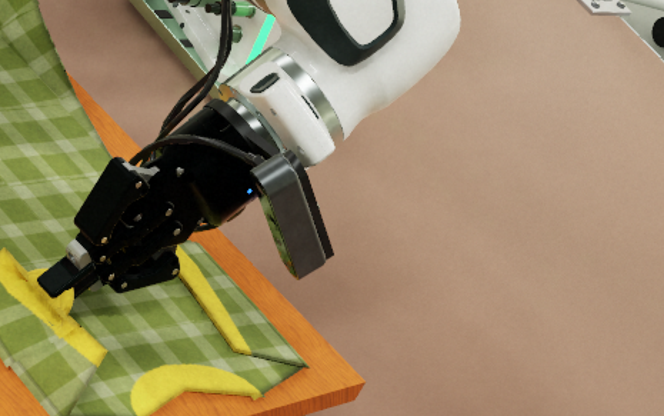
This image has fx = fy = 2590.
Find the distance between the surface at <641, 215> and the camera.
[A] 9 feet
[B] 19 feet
A
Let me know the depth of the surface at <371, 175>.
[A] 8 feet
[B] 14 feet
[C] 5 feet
A
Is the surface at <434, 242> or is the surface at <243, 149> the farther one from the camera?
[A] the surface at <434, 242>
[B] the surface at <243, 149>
A
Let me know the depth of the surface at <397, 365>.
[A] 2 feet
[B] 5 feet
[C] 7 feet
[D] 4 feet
C
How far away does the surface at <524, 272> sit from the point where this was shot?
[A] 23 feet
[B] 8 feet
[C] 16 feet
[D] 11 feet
B
